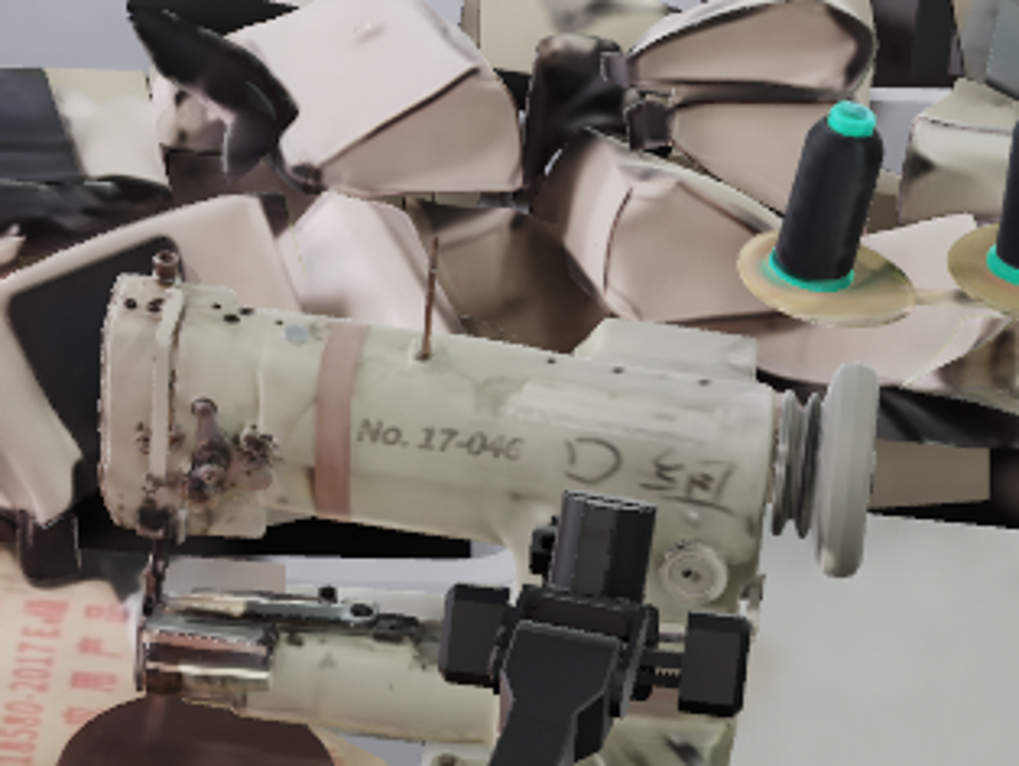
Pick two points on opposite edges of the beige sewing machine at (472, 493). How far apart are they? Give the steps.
Real size ≈ 43.0 cm
Edges: (100, 451), (762, 527)
Size in the image = sqrt((762 - 100)^2 + (527 - 451)^2) = 666 px
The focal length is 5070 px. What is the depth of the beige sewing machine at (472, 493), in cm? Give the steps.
Distance from the camera = focal length * real size / size in the image = 5070 * 43.0 / 666 = 327.3 cm
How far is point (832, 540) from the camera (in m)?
3.192
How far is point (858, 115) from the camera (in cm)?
349.4
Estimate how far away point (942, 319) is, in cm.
378.2
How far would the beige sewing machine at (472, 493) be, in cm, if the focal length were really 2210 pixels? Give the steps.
Distance from the camera = focal length * real size / size in the image = 2210 * 43.0 / 666 = 142.7 cm
